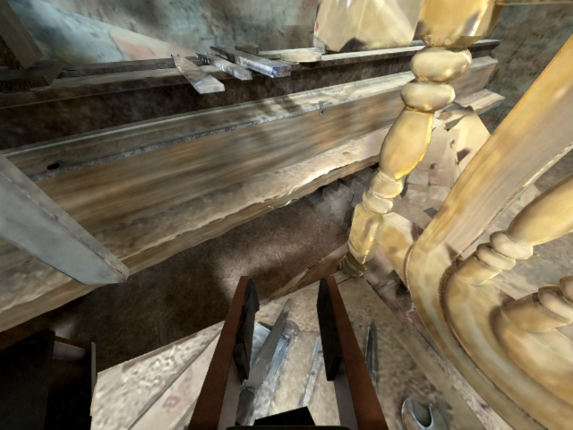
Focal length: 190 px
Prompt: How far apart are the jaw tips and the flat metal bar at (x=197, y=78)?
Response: 0.253 metres.

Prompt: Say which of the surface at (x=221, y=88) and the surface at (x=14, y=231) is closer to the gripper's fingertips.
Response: The surface at (x=14, y=231).

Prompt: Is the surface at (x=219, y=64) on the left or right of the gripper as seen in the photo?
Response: Left.

